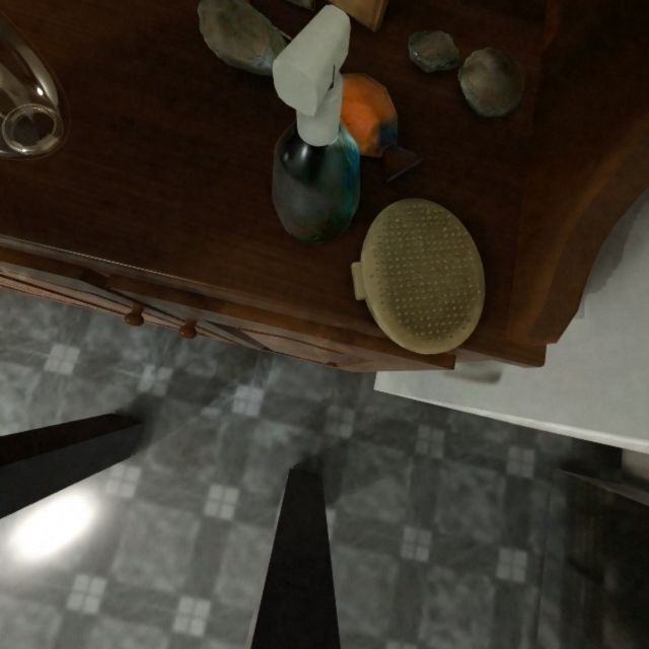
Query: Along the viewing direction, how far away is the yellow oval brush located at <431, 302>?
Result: 7.9 inches
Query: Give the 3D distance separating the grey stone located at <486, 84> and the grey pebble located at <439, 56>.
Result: 1.8 inches
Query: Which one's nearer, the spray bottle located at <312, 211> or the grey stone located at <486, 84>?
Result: the spray bottle
